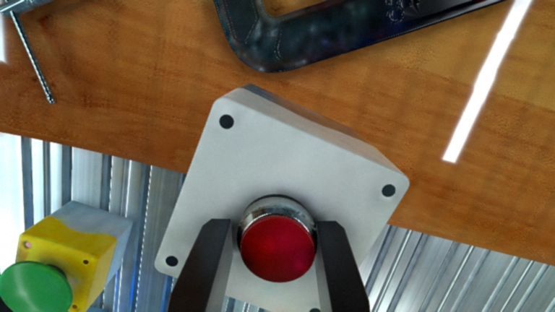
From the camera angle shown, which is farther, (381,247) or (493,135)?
(381,247)

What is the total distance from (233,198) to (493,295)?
1.392 feet

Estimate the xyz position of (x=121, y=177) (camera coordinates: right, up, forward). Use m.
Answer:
(-0.166, -0.023, 0.298)

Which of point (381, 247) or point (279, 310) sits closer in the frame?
point (279, 310)

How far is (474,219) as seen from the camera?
1.039 ft

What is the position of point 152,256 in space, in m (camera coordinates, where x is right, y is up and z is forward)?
(-0.146, -0.117, 0.329)

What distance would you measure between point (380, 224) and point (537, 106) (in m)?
0.290

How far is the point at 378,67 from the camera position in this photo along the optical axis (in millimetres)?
265

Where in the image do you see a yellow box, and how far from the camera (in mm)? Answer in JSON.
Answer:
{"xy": [39, 282], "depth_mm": 231}

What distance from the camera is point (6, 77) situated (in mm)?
264

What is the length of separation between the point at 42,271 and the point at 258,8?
0.279 metres

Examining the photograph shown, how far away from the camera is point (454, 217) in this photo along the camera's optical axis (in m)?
0.316

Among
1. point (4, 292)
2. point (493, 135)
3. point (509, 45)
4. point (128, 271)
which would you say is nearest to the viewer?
point (4, 292)

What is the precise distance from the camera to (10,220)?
312mm

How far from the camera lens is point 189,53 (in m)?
0.260

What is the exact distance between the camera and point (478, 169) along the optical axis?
0.298 metres

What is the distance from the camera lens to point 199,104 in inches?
10.78

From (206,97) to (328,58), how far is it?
0.398 feet
